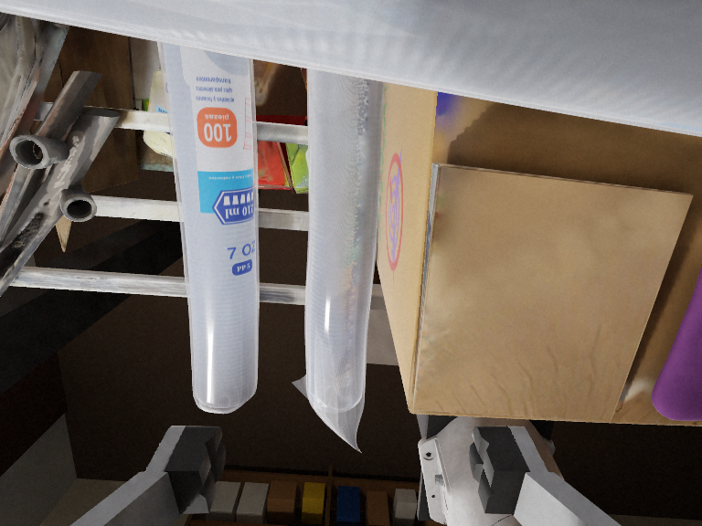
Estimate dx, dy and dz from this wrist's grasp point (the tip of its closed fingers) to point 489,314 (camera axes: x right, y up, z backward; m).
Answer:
(0.064, 0.032, -0.052)

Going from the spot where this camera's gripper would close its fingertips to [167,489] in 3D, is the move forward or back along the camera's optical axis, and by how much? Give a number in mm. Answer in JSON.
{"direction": "back", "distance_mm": 20}

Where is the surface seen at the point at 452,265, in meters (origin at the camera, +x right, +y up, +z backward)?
(0.043, -0.001, -0.164)

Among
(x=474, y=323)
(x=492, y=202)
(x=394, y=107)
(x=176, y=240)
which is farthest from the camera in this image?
(x=176, y=240)

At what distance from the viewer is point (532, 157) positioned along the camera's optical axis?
0.536 feet

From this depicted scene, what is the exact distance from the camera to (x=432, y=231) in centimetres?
15.7

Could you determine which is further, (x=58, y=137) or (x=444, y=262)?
(x=58, y=137)

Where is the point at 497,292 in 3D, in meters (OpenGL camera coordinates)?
(0.065, -0.013, -0.171)

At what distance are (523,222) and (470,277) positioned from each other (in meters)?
0.03

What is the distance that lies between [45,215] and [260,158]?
347 mm

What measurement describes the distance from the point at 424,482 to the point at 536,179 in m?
0.54

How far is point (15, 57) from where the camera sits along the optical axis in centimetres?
31.9

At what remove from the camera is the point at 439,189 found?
0.492 ft

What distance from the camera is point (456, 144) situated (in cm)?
16.1

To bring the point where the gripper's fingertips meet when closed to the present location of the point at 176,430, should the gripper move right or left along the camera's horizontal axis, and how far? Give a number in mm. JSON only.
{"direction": "left", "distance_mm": 51}

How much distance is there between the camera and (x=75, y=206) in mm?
408

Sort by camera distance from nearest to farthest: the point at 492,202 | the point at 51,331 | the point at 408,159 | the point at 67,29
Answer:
1. the point at 492,202
2. the point at 408,159
3. the point at 67,29
4. the point at 51,331

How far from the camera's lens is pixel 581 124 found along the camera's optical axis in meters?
0.16

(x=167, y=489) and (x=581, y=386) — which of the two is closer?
(x=167, y=489)

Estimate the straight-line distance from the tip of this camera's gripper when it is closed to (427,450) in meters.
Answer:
0.47

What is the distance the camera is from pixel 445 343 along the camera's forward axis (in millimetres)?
181

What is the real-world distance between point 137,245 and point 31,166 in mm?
924

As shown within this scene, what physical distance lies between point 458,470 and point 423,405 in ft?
1.10

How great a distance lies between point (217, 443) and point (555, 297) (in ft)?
0.49

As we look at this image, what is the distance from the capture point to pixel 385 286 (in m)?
0.32

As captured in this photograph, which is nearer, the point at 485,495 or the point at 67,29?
the point at 485,495

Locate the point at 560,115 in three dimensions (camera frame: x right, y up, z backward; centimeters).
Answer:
(8.6, 6.1, -15.8)
